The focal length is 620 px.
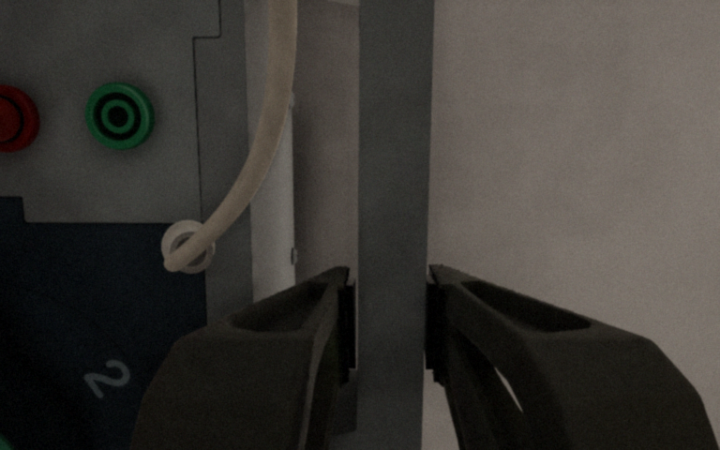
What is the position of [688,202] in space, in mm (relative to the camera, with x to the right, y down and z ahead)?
(111, -7, 208)

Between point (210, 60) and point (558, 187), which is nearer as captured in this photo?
point (210, 60)

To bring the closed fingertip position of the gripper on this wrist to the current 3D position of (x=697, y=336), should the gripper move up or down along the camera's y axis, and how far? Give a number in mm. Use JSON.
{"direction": "down", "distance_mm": 20}

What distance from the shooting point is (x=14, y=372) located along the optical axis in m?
0.131

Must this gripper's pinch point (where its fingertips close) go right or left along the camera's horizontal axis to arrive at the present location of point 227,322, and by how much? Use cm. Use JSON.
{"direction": "left", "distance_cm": 2.8}

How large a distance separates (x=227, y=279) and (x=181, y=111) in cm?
3.6

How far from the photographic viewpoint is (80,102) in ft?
0.407

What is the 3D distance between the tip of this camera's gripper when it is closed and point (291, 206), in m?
0.063

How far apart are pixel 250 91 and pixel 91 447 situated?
0.289 feet

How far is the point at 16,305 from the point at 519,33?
161mm

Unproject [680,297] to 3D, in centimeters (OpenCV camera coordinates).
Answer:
(11.2, 2.5, 21.5)

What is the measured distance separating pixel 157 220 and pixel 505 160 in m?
0.121

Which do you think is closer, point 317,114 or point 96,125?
point 96,125

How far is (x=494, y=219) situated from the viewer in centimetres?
21.0

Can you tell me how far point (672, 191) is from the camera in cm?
20.7

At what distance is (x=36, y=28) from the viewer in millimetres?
121

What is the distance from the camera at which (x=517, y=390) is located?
3.44 inches

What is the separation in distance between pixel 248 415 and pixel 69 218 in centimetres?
7.4

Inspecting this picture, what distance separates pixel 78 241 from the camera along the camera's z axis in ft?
0.427

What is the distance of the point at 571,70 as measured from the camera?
0.654 ft

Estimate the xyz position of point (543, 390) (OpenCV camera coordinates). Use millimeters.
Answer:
(24, 22, 81)

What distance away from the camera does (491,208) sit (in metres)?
0.209

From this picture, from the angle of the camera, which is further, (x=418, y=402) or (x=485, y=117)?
(x=485, y=117)

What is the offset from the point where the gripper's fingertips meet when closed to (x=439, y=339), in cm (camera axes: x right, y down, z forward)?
(1.0, 0.5, -1.6)

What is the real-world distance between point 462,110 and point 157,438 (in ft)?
0.505
